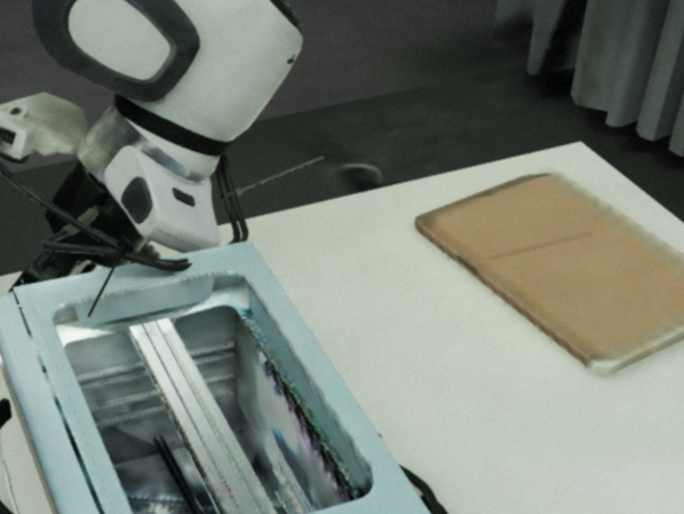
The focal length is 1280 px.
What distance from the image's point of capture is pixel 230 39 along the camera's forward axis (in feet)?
2.809

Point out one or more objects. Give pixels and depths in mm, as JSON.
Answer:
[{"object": "brown cutting board", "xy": [629, 291], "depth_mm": 1176}]

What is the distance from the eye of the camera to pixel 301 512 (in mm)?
824

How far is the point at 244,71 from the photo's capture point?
865 mm

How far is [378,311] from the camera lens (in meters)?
1.143

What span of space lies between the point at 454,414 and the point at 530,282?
0.193 meters

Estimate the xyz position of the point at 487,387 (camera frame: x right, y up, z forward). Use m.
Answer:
(0.122, -0.109, 1.070)

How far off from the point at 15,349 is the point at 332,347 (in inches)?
15.32

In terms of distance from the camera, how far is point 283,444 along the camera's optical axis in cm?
83.3

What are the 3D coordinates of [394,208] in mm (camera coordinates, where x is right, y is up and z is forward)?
(52, 48, 1281)

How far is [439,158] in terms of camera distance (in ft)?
9.376

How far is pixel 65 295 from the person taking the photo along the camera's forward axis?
0.796 metres

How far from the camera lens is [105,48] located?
2.730ft
